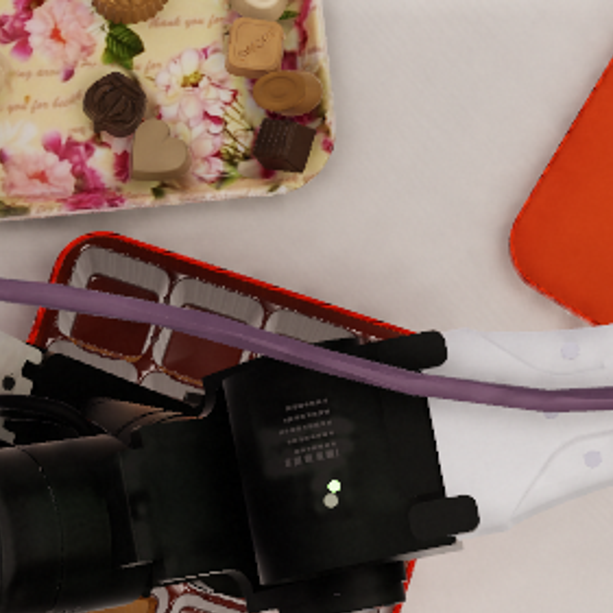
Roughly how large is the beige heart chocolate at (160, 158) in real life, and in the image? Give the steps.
Real size ≈ 2.7 cm
Endpoints: (160, 120), (160, 181)
Size in the image = 181 − 120 = 61 px
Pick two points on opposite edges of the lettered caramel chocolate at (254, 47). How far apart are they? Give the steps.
Real size ≈ 2.6 cm
Endpoints: (251, 78), (258, 19)
Size in the image = √((258 − 251)² + (78 − 19)²) = 59 px
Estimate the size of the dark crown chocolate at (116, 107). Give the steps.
Real size ≈ 2.7 cm
Endpoints: (100, 78), (130, 132)
Size in the image = √((130 − 100)² + (132 − 78)²) = 62 px
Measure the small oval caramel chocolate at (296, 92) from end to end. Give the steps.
Real size ≈ 3.1 cm
Endpoints: (253, 92), (322, 92)
Size in the image = 322 − 253 = 69 px
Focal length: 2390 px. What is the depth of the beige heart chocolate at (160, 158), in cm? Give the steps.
Depth = focal length × real size / size in the image = 2390 × 2.7 / 61 = 105.8 cm
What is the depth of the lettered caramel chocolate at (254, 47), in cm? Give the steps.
Depth = focal length × real size / size in the image = 2390 × 2.6 / 59 = 105.3 cm
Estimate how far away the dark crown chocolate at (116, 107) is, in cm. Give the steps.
Depth = focal length × real size / size in the image = 2390 × 2.7 / 62 = 104.1 cm
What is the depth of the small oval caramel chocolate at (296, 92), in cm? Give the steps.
Depth = focal length × real size / size in the image = 2390 × 3.1 / 69 = 107.4 cm
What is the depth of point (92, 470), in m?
0.77
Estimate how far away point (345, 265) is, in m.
1.08
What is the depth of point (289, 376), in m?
0.74
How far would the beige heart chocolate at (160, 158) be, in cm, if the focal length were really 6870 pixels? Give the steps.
Depth = focal length × real size / size in the image = 6870 × 2.7 / 61 = 304.1 cm
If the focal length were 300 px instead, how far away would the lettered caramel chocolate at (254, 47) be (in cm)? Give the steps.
Depth = focal length × real size / size in the image = 300 × 2.6 / 59 = 13.2 cm
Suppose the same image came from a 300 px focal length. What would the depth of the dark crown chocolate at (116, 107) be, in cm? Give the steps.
Depth = focal length × real size / size in the image = 300 × 2.7 / 62 = 13.1 cm
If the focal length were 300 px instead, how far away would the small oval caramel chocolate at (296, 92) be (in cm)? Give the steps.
Depth = focal length × real size / size in the image = 300 × 3.1 / 69 = 13.5 cm
